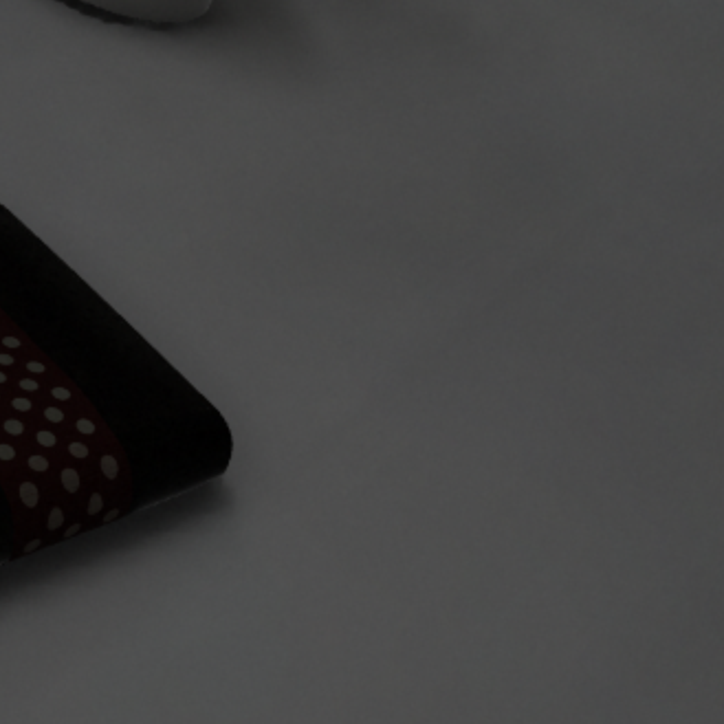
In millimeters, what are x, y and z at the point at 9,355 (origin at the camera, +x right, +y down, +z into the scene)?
(-79, -2, 247)

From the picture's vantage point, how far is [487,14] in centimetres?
59.5

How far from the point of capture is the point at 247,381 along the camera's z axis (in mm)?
309

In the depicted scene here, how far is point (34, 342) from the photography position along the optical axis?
254mm

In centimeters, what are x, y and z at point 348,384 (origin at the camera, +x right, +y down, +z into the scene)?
(-0.5, 0.6, 32.4)

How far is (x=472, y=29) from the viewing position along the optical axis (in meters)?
0.572

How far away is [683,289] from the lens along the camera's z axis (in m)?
0.434

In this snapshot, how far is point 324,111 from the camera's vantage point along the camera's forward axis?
45.3 cm

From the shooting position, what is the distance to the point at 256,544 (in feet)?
0.868

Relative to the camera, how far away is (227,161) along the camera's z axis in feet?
1.305

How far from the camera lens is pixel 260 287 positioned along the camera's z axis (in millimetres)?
346

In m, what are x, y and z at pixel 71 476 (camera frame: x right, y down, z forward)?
(-0.060, 0.024, 0.230)
